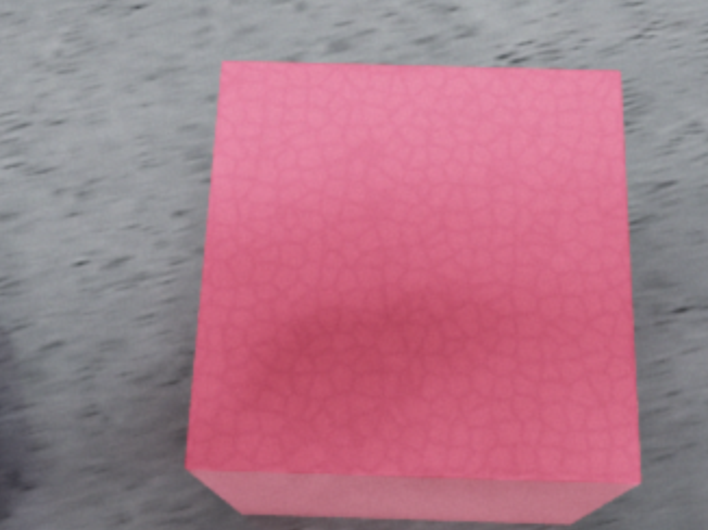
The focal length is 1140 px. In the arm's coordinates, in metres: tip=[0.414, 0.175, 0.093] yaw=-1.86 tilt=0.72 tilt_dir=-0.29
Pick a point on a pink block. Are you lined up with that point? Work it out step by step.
Pink block: pixel (370, 387)
Where the gripper would land, going straight down: (398, 523)
Gap right in the picture: about -0.006 m
Gap up in the picture: about 0.012 m
Picture right, in the arm's axes = (cos(yaw), sin(yaw)) = (cos(-1.86), sin(-1.86)) = (-0.285, -0.958)
Picture up, in the arm's axes = (-sin(yaw), cos(yaw)) = (0.958, -0.285)
Move = gap right * picture right + gap up * picture up = -0.006 * (-0.285, -0.958) + 0.012 * (0.958, -0.285) = (0.013, 0.002) m
New position = tip + move = (0.414, 0.175) + (0.013, 0.002) = (0.427, 0.177) m
Distance to move = sqrt(0.013^2 + 0.002^2) = 0.013 m
Lined up (within 0.02 m)? 0.013 < 0.02, so yes
